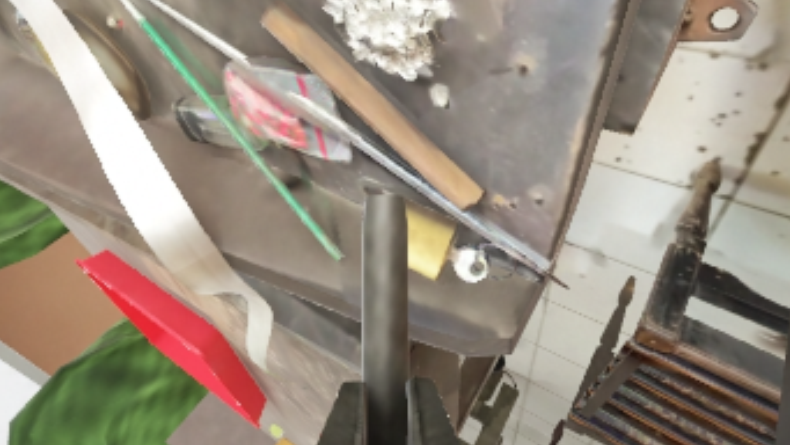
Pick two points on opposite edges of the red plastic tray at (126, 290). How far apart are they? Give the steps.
True size ≈ 31.9 cm
Edges: (87, 259), (265, 401)
Apparent size = √((265 - 87)² + (401 - 259)²) = 228 px
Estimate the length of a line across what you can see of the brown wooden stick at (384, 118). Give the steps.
True size ≈ 9.8 cm
Edges: (266, 7), (474, 203)
Apparent size = √((474 - 266)² + (203 - 7)²) = 286 px
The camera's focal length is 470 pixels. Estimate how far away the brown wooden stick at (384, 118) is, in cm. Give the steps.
Depth = focal length × true size / apparent size = 470 × 9.8 / 286 = 16.1 cm
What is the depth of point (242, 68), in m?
0.196
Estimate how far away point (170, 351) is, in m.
0.789
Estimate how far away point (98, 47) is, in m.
0.263
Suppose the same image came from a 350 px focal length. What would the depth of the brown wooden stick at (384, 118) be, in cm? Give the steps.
Depth = focal length × true size / apparent size = 350 × 9.8 / 286 = 12.0 cm
